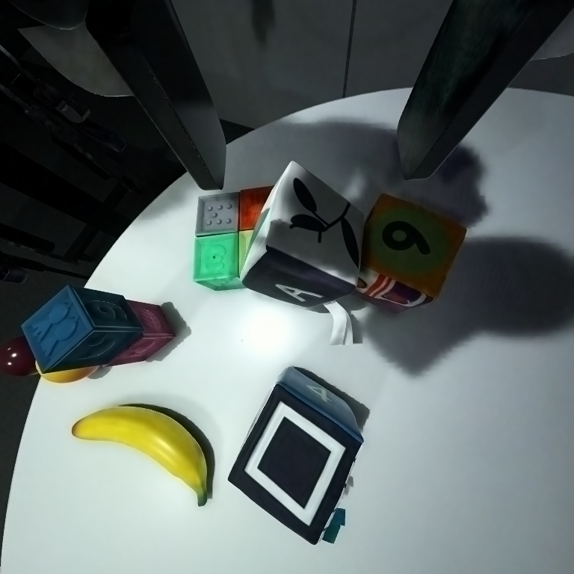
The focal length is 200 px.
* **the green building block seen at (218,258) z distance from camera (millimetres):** 226
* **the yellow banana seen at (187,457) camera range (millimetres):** 203
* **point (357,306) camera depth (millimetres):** 243
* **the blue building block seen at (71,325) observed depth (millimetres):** 169
